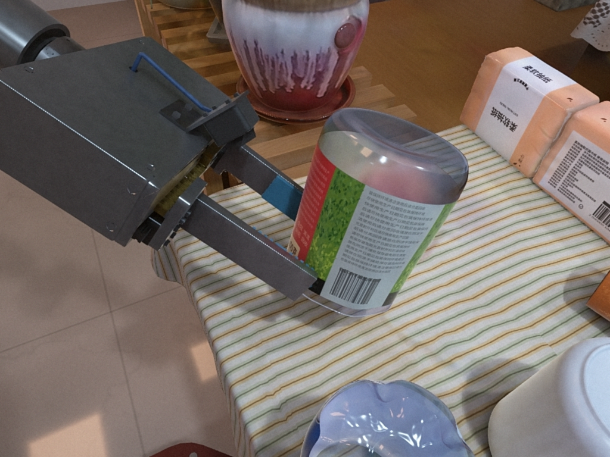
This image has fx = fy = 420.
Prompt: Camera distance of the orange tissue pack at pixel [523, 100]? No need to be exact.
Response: 41 cm.

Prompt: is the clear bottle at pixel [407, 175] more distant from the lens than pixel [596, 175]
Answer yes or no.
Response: No.

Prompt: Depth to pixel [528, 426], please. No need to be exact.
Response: 23 cm.

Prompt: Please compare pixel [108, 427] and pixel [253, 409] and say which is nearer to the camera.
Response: Pixel [253, 409].

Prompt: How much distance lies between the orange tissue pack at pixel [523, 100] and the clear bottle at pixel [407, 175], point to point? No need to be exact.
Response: 29 cm.

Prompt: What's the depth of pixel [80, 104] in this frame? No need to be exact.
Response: 20 cm.

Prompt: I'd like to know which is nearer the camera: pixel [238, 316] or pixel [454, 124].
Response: Pixel [238, 316].

